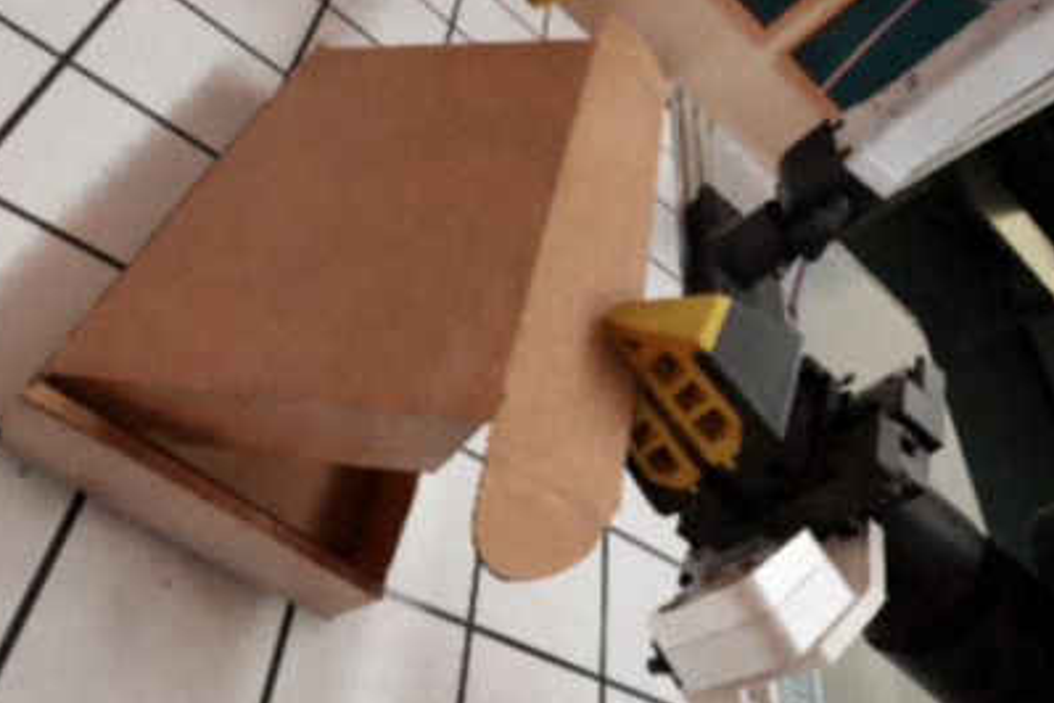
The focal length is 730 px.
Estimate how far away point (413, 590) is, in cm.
37.1
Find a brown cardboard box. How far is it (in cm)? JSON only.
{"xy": [199, 387], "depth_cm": 23.6}
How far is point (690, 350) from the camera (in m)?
0.234
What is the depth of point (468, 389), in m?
0.220
